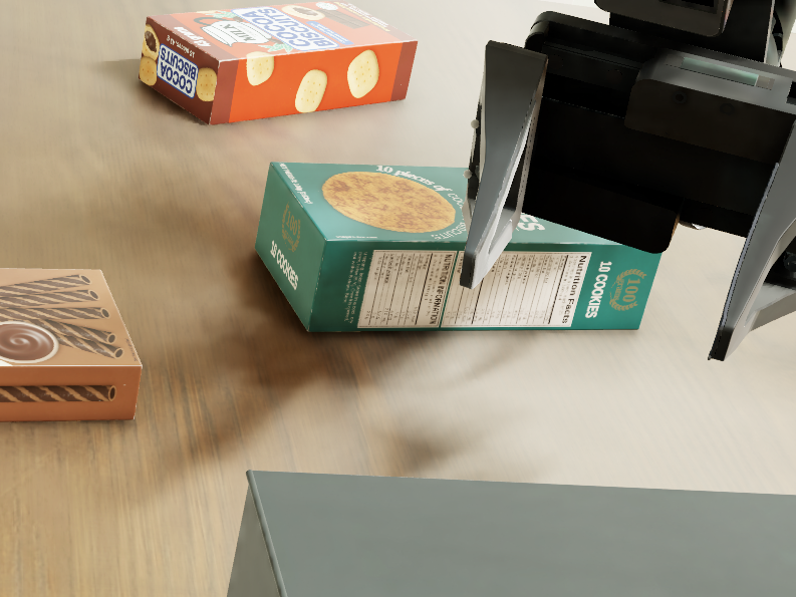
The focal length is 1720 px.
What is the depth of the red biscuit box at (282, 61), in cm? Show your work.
Actual span ~ 15.6 cm
Edges: (138, 73), (416, 50)
Span in pixels = sqrt((416 - 138)**2 + (73 - 50)**2) = 279 px
Distance = focal length * actual span / span in pixels = 1720 * 15.6 / 279 = 96.2 cm
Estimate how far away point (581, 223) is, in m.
0.590
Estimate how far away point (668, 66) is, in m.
0.547
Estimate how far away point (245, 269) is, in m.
0.749
